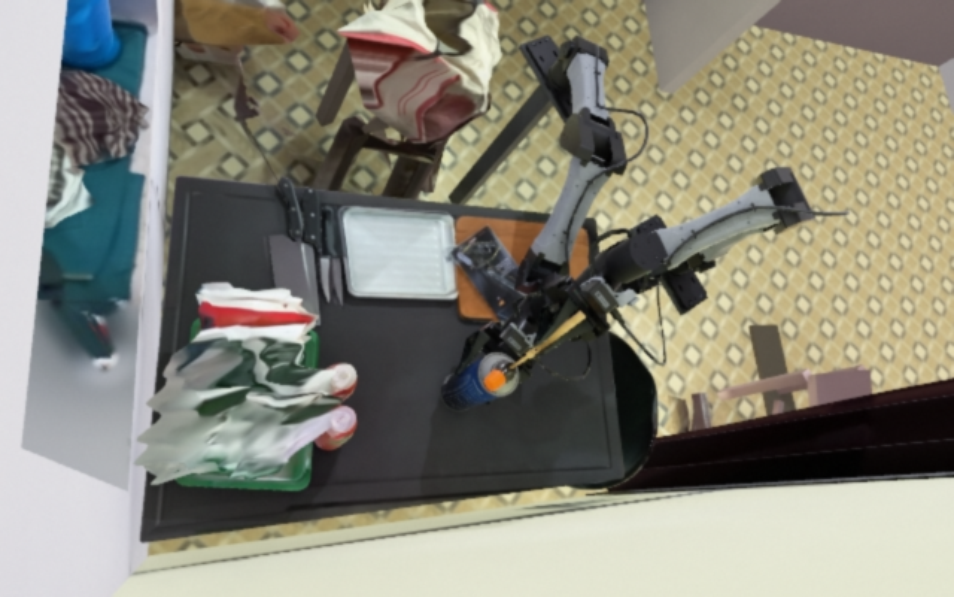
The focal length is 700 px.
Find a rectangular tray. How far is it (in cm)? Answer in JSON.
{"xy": [374, 261], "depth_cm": 123.6}
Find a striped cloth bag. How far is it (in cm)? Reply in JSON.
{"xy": [446, 76], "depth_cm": 144.4}
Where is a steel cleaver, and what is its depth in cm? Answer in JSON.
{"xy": [304, 287], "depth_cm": 117.4}
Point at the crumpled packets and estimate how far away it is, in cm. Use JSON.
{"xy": [233, 382], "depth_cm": 100.8}
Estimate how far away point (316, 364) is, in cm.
110.1
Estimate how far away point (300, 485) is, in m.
1.042
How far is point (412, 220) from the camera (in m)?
1.286
